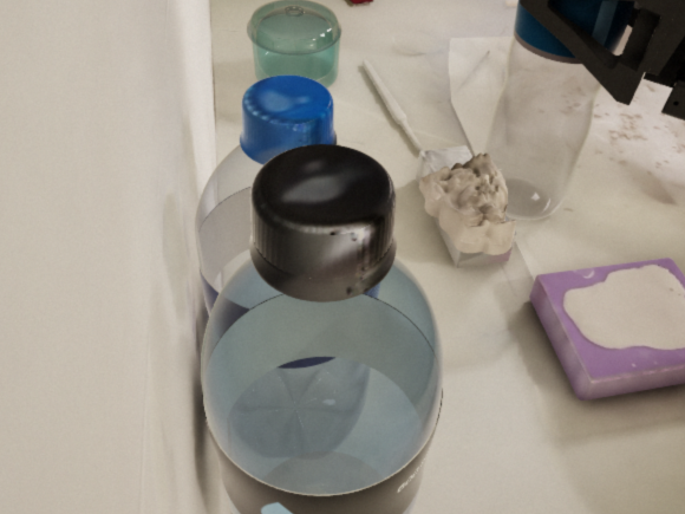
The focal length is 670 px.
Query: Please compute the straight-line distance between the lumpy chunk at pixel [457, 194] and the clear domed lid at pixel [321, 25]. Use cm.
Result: 20.5
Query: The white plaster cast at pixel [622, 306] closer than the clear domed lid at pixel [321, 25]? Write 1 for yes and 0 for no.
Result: 1
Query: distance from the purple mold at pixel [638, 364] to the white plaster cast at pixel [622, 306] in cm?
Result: 3.9
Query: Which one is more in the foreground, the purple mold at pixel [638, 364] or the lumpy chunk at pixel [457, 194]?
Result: purple mold
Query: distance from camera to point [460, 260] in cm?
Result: 41.9
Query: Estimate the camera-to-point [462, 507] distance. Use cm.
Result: 32.1
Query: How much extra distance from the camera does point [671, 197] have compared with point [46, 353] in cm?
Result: 41.7
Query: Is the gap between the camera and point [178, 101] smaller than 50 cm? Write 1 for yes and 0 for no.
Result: 1
